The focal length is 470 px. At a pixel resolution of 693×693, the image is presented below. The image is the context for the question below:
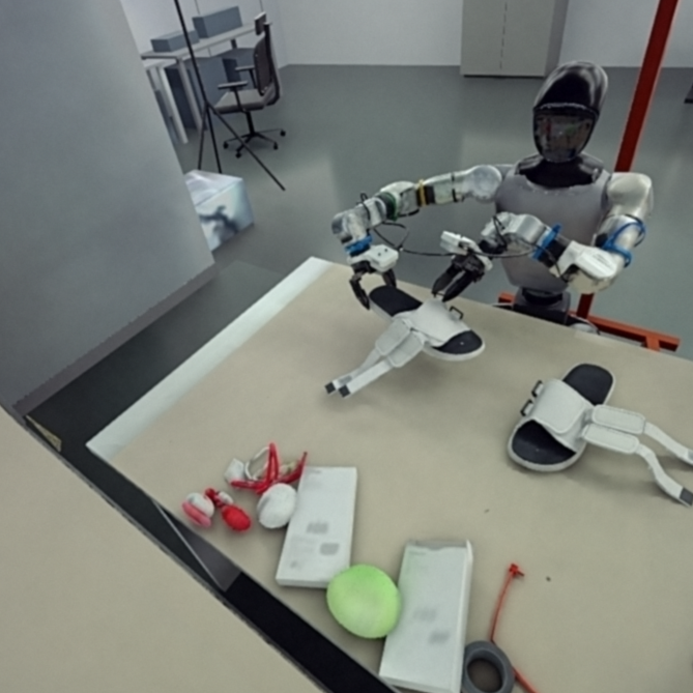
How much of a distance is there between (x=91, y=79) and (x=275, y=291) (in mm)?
1475

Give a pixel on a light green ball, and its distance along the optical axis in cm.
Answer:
[354, 586], 64.3 cm

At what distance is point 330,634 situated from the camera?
25.52 inches

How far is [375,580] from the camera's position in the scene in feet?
2.13

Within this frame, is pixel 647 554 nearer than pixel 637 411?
Yes

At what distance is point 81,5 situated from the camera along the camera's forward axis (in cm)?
183.0

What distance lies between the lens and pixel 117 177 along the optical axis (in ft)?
7.10

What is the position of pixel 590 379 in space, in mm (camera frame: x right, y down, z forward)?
(455, 62, 890)

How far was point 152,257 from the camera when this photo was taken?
2450 millimetres

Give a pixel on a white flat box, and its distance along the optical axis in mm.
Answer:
[310,560], 702 mm

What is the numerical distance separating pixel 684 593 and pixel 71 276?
2.37 metres

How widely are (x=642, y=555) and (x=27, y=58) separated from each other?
7.843 ft

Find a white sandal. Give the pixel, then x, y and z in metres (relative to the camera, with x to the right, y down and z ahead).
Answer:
(576, 409), at (0.391, 0.108, 0.812)

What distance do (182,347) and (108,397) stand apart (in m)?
0.42

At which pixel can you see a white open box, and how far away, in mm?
[432,596], 628 mm

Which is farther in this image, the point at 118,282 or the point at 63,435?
the point at 118,282

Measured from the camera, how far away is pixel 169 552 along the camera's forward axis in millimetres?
1491

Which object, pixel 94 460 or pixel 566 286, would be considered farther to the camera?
pixel 94 460

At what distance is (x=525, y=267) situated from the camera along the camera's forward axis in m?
1.10

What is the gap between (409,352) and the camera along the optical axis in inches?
35.35

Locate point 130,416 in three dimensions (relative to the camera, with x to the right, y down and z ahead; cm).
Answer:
(-46.7, 15.2, 99.6)
